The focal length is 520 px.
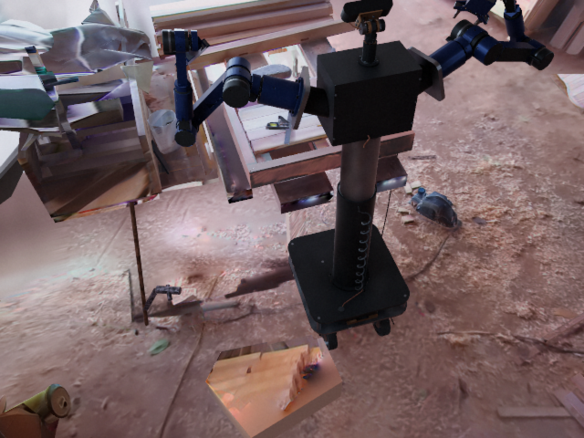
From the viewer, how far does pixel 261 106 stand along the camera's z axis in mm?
2489

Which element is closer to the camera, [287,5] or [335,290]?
[335,290]

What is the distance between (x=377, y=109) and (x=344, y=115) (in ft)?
0.370

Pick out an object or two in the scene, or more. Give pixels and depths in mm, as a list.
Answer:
- pale plank (256, 132): 2346 mm

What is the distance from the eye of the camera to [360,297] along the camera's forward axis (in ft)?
8.038

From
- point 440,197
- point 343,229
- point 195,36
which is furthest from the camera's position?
point 440,197

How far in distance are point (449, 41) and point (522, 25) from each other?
293 mm

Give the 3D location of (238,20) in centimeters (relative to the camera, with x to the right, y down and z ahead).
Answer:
(-30.8, -114.4, 301.5)

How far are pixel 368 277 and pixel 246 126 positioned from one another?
915 mm

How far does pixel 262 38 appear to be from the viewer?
9.758ft

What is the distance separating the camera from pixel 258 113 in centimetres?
244.2

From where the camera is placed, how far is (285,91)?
1656 millimetres

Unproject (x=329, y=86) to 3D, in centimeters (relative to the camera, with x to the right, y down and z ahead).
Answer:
(11.8, -41.5, 163.3)

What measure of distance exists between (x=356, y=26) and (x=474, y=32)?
458mm

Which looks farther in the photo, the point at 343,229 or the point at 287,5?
the point at 287,5

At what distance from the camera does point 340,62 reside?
166.4 cm

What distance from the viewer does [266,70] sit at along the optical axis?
275.7 cm

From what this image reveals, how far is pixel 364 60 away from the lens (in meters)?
1.643
